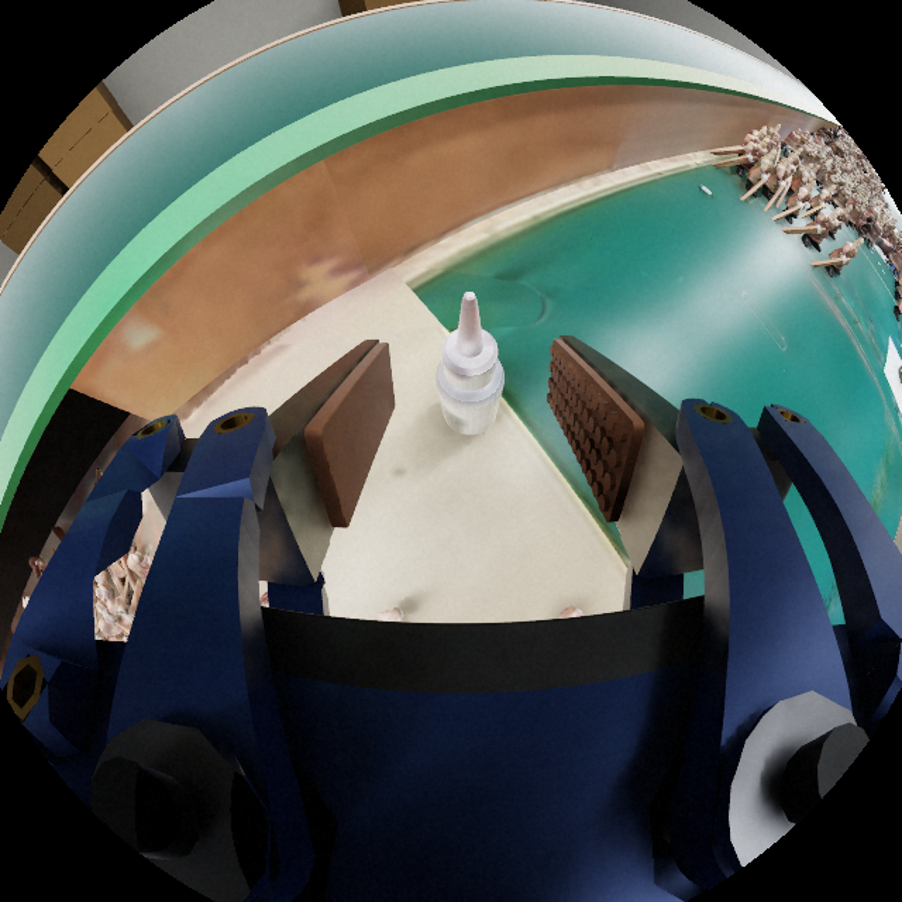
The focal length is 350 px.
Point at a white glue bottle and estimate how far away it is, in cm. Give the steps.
Position in the image: (474, 409)
Endpoints: (435, 381), (504, 381)
Size in pixels = 504 - 435 = 69 px
Physical size ≈ 2.3 cm
Depth = focal length · physical size / size in pixels = 350 · 2.3 / 69 = 11.7 cm
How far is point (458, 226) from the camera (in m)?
0.178
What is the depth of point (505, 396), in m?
0.161
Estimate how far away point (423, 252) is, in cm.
18.1
